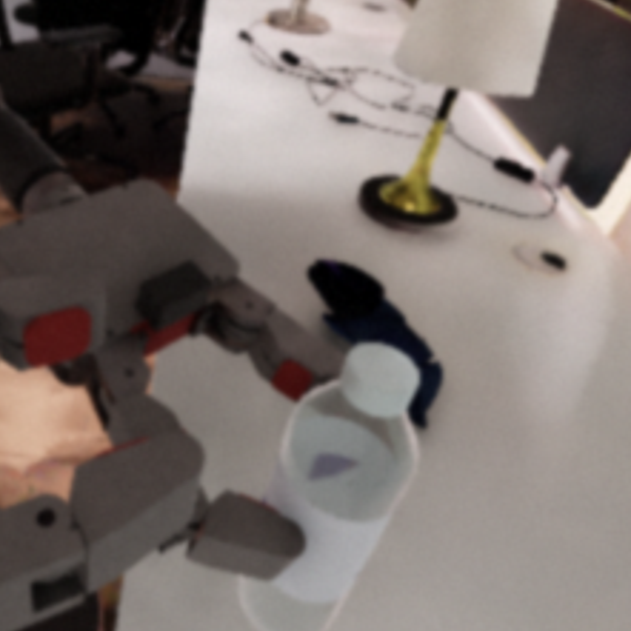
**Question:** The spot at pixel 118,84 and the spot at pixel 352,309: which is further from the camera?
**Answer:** spot at pixel 118,84

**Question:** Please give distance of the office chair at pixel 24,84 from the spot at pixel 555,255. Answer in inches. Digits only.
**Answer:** 62.6

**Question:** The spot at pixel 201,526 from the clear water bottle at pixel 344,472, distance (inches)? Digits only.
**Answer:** 3.0

